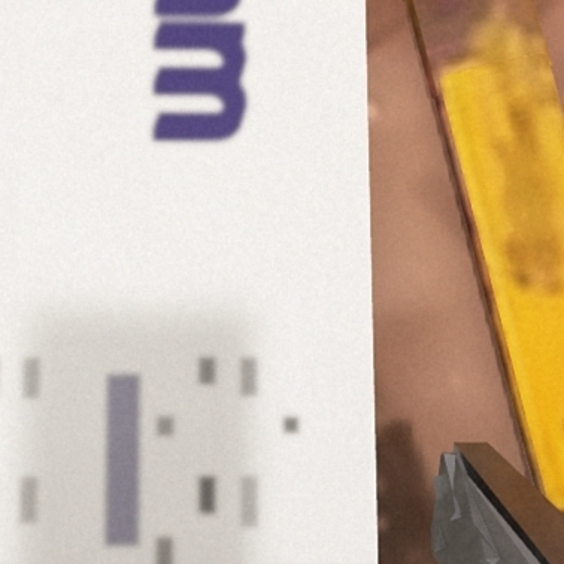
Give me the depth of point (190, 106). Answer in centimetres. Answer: 7.7
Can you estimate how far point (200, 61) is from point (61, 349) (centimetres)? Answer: 4.0
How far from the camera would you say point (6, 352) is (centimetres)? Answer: 7.1
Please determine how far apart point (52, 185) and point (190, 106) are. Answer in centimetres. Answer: 2.0
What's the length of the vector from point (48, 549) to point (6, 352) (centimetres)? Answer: 2.4
